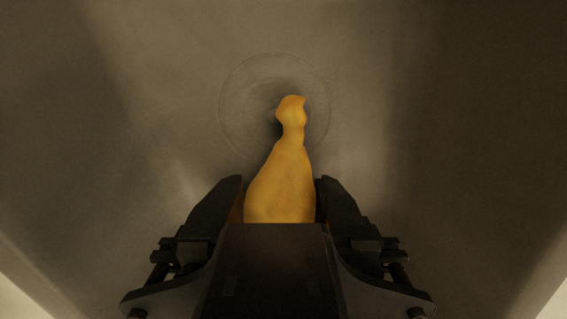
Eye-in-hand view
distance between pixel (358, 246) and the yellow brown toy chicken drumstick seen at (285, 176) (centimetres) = 4.4
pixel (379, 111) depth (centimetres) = 11.5
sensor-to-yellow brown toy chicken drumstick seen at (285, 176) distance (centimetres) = 10.5
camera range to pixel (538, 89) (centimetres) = 6.0
